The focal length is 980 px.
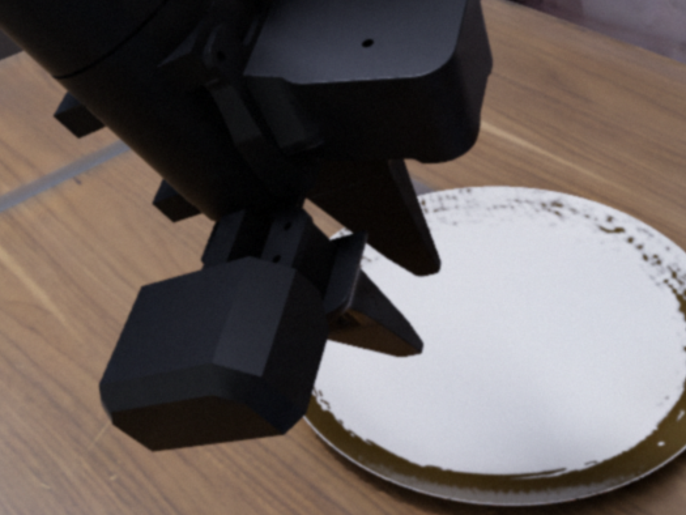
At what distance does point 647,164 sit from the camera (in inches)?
27.69

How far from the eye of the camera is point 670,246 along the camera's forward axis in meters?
0.611

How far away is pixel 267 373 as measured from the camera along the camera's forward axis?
0.242m

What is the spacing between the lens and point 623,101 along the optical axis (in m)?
0.770

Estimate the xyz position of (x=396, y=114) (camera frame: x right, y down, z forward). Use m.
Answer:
(0.014, -0.036, 0.248)

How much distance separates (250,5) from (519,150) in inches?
19.06

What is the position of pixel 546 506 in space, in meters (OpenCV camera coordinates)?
(0.102, 0.124, 0.489)

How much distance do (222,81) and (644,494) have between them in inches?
13.41

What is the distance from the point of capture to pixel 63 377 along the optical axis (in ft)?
1.928

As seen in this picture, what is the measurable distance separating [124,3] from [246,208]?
0.232 ft

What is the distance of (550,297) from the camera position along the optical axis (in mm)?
602

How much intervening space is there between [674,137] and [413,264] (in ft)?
1.415

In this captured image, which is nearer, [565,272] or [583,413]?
[583,413]

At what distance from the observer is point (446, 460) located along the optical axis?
20.19 inches

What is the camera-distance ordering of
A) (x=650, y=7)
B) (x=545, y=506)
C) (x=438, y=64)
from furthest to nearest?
(x=650, y=7) → (x=545, y=506) → (x=438, y=64)

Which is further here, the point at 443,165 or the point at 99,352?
the point at 443,165

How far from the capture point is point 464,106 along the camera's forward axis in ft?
0.818

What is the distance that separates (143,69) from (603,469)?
0.341 metres

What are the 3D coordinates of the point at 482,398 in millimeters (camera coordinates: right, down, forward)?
(78, 78, 544)

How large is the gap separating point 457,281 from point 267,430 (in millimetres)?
382

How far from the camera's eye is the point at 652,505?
1.590 feet

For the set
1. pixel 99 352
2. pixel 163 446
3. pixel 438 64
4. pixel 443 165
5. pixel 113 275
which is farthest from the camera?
pixel 443 165
